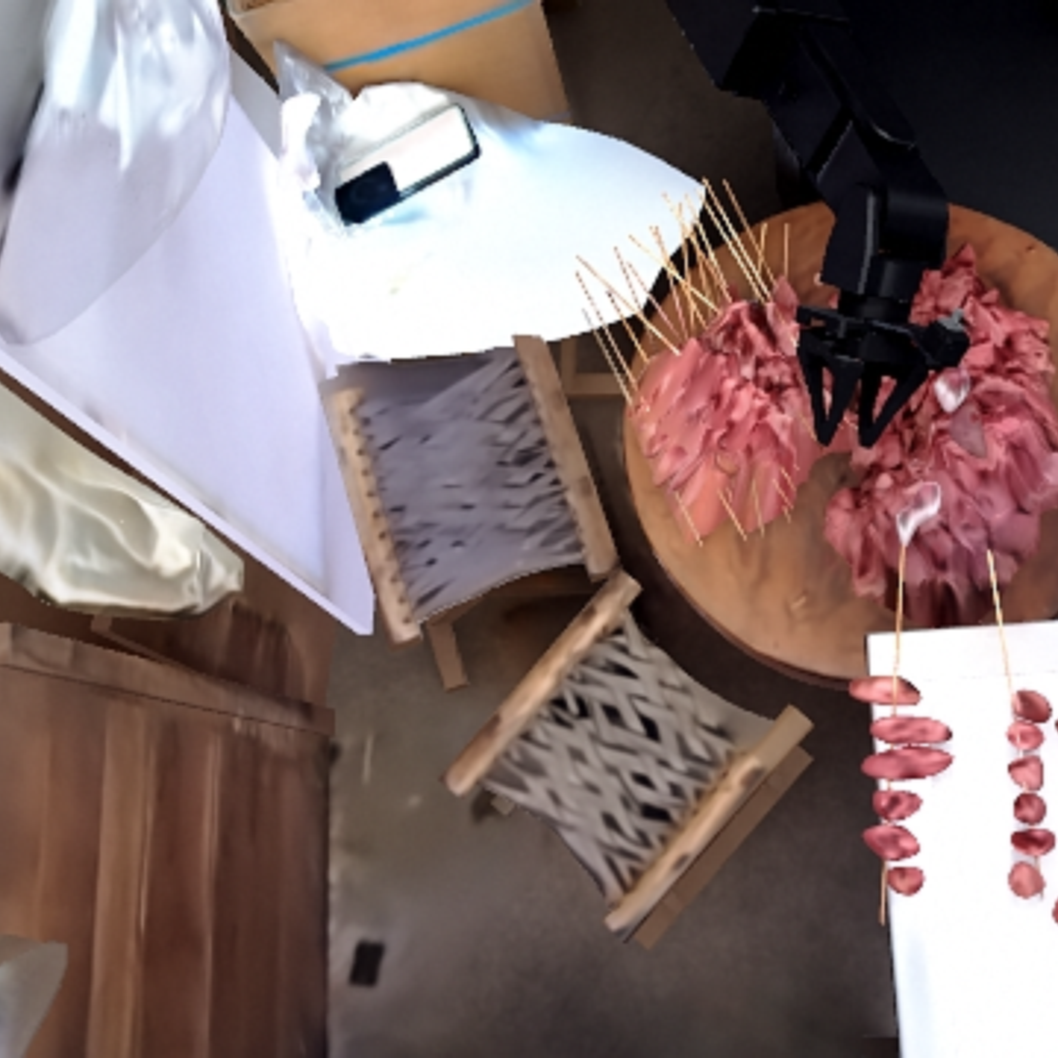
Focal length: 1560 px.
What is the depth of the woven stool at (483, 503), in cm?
159.2
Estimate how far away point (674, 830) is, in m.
1.477
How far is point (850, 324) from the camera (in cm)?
115.1
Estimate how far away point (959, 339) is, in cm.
111.1
